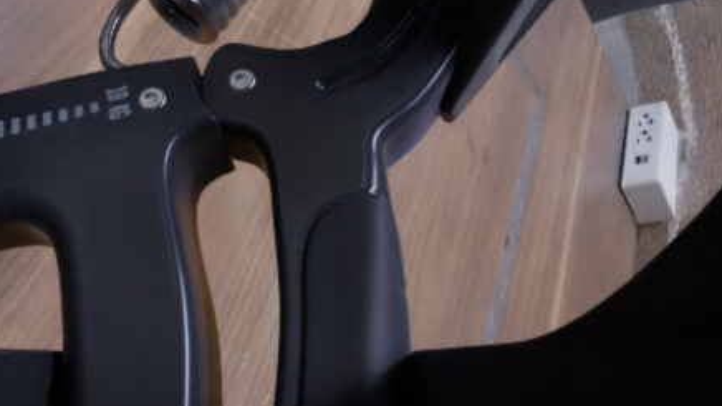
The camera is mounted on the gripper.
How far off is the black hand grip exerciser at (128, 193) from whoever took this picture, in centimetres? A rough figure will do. Estimated at 10 cm.
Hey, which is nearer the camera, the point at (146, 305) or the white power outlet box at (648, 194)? Closer: the point at (146, 305)
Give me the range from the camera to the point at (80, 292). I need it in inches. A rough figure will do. Close to 4 in.
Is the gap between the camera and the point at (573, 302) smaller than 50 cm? No.
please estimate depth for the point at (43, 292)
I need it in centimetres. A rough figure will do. 26 cm.
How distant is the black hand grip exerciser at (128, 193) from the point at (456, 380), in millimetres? It comes to 54 mm.
